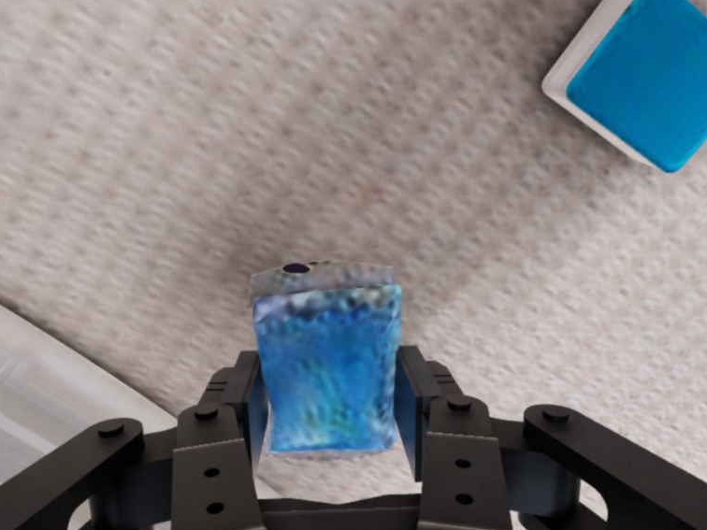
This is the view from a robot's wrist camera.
camera range to the blue packet at pixel (327, 395) (inches): 5.7
dist point (545, 7) to the blue packet at pixel (327, 395) (inches): 5.0
camera range to point (352, 457) (inches): 6.6
point (545, 7)/point (425, 478) closer to camera: point (425, 478)
point (600, 193) distance to camera (inches): 7.1
point (113, 298) depth value (inches): 7.1
